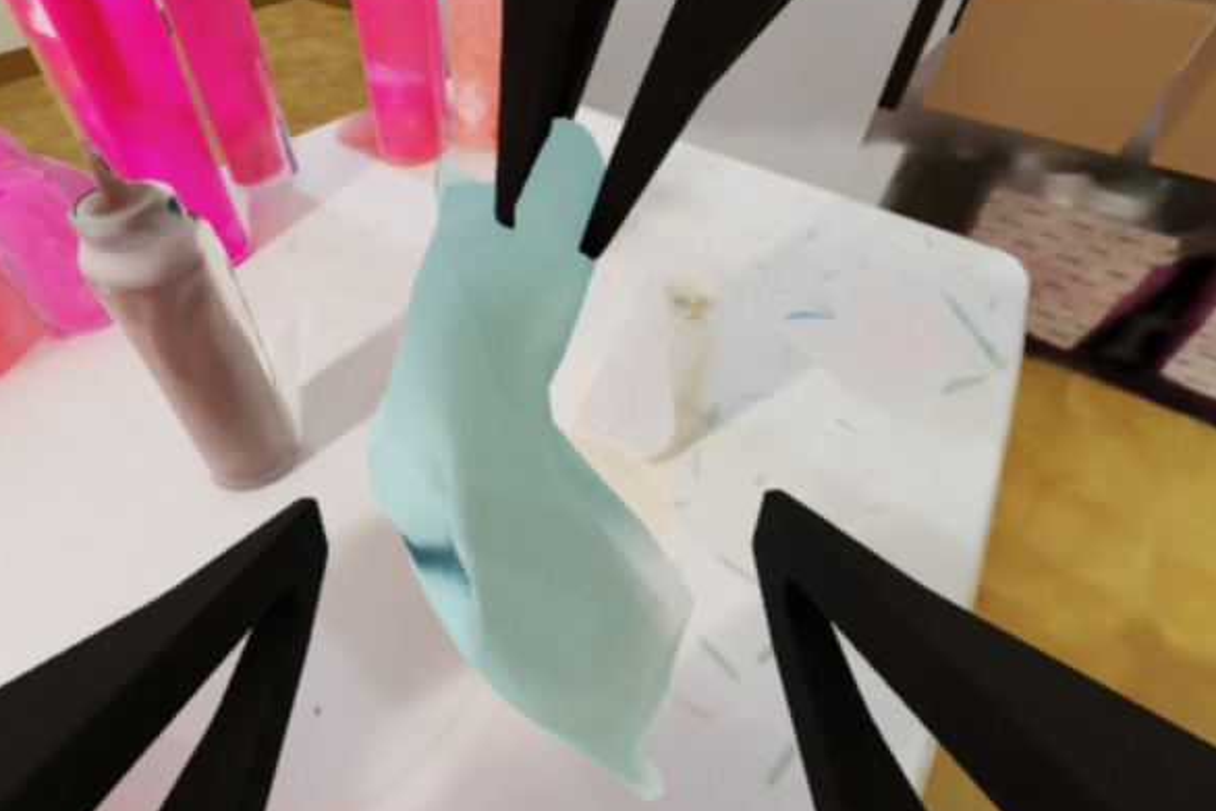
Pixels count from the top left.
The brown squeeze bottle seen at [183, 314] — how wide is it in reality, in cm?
6.2 centimeters
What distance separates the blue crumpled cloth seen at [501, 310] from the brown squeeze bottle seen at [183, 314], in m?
0.277 meters
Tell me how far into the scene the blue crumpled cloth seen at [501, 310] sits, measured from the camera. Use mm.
91 millimeters
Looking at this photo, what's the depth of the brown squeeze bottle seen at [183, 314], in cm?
31.1 centimeters
